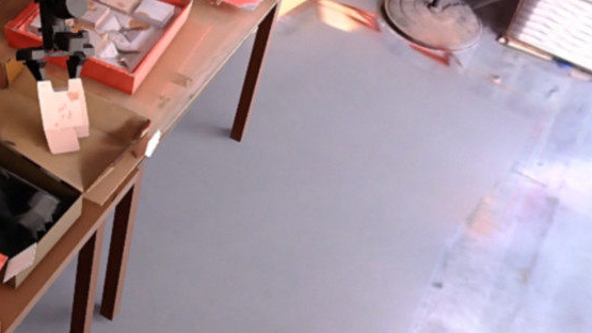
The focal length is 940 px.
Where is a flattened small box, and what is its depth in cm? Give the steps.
Position in the image: (56, 119)
Opposite edges: (60, 87), (70, 151)
Size in the image = sqrt((70 - 60)^2 + (151 - 87)^2) = 65 px
Physical size ≈ 15.3 cm
Distance from the camera = focal length * physical size / size in the image = 940 * 15.3 / 65 = 221.3 cm
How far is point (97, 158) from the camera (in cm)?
213.4
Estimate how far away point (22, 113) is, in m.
2.199
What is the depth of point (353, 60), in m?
3.761
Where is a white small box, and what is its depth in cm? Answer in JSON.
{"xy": [162, 13], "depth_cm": 250.8}
